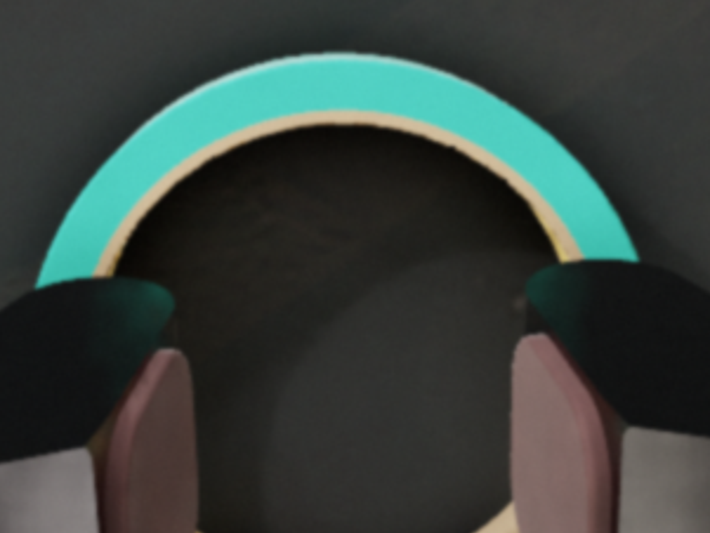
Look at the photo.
If you stretched a string from the teal tape roll at x=173, y=142 straight to the spot at x=418, y=57, how long would it be?
[a] 0.01 metres
[b] 0.04 metres
[c] 0.02 metres
[d] 0.08 metres
Answer:
b
More than 0.3 metres between the camera and the teal tape roll at x=173, y=142?
[a] No
[b] Yes
Answer:
a
Compared with the spot at x=418, y=57, is the spot at x=602, y=416 closer to the camera?
[a] No
[b] Yes
Answer:
b
